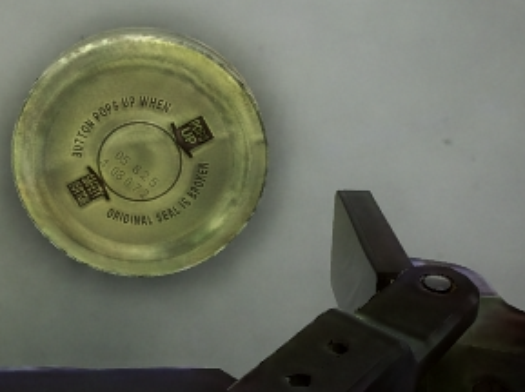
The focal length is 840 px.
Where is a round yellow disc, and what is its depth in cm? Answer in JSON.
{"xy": [175, 191], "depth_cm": 21.6}
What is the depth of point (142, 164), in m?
0.214
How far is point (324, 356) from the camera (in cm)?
9.9
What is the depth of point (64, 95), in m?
0.208
